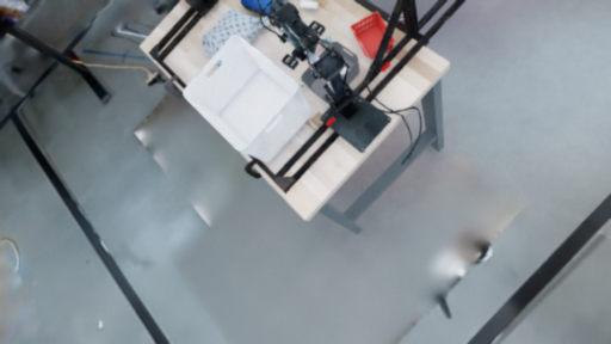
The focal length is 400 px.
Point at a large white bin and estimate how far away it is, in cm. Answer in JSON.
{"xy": [242, 111], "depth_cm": 161.7}
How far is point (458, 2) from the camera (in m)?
1.415
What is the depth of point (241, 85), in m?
1.635
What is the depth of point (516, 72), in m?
2.122
